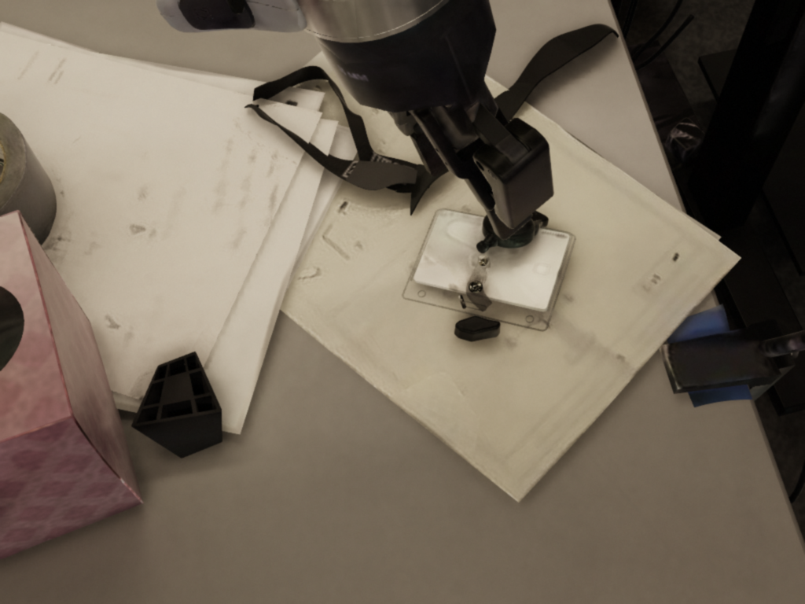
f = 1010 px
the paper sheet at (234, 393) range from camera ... 57.1 centimeters
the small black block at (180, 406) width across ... 4.6 centimeters
